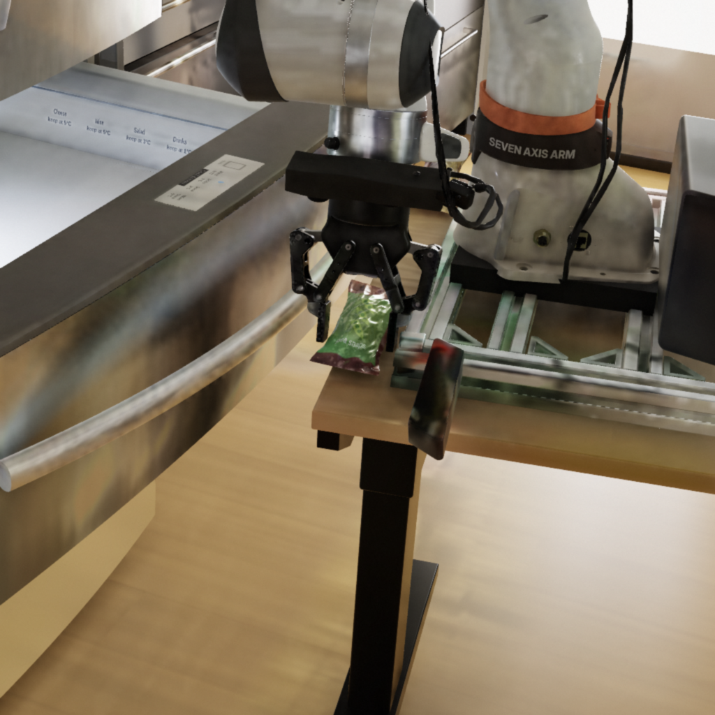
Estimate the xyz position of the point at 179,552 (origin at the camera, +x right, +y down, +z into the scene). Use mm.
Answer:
(-286, 314, 2225)

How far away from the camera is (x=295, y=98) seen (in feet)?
3.79

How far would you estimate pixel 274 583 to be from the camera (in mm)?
2169

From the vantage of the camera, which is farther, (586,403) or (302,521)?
(302,521)

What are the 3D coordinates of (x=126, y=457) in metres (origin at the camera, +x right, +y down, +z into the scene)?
(-0.212, 0.092, 1.264)

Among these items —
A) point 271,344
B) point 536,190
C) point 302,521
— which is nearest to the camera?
point 536,190

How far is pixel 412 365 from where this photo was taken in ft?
4.09

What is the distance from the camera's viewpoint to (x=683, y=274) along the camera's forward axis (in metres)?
1.22

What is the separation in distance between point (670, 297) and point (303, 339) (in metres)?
1.70

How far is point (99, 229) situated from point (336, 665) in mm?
968

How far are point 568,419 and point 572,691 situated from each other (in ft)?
2.86

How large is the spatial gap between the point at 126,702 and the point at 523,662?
0.58 m

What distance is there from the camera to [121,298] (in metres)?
1.18

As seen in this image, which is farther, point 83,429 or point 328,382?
point 328,382

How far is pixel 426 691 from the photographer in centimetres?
197.0

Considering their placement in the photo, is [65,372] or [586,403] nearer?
[65,372]

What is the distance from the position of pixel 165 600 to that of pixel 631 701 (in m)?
0.71

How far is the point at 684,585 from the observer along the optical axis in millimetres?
2219

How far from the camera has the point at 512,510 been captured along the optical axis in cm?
238.1

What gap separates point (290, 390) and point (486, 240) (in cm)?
135.6

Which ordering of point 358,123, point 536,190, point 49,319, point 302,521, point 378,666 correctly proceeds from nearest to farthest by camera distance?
point 49,319, point 358,123, point 536,190, point 378,666, point 302,521

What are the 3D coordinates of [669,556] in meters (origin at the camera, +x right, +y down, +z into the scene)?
(0.516, 0.329, 2.287)

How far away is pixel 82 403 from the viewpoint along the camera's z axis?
1170 mm
